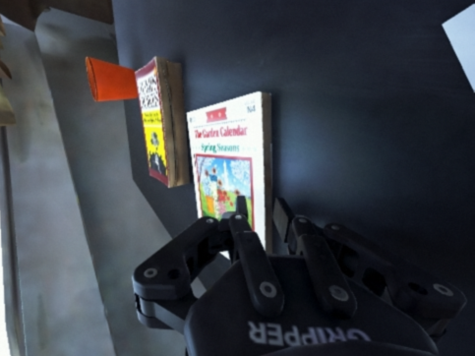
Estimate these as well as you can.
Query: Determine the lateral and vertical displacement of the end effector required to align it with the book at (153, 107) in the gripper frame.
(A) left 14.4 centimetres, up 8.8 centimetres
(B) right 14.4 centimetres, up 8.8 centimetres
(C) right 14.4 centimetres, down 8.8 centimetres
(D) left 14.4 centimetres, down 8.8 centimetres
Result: A
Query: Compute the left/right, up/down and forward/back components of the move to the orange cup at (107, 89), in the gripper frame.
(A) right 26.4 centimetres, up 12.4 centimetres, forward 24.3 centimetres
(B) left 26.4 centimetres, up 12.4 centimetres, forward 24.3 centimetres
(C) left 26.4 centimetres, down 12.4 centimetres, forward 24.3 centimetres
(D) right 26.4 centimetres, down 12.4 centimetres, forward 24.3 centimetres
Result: B
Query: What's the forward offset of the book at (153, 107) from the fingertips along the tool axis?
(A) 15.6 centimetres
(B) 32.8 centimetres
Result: A
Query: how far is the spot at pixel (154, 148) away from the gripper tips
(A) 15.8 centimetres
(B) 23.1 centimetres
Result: B
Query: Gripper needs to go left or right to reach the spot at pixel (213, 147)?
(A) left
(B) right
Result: A
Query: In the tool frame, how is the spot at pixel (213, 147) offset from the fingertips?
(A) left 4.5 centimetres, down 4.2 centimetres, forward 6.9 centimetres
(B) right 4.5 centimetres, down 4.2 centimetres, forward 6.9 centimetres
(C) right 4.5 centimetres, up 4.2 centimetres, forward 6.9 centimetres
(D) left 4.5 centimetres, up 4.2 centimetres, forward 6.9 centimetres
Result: D
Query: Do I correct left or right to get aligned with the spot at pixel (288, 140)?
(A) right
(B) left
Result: A
